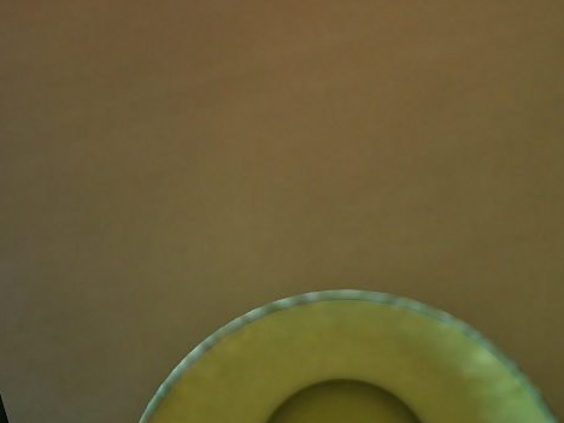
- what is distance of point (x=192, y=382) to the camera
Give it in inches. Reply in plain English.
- Along the camera's viewing axis, point (x=192, y=382) is 5.0 in out.
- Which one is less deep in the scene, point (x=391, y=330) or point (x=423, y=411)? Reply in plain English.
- In the depth comparison of point (x=391, y=330) and point (x=423, y=411), the closer one is point (x=391, y=330).
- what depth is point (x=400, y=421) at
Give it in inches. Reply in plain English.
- In camera coordinates, point (x=400, y=421) has a depth of 7.6 in.
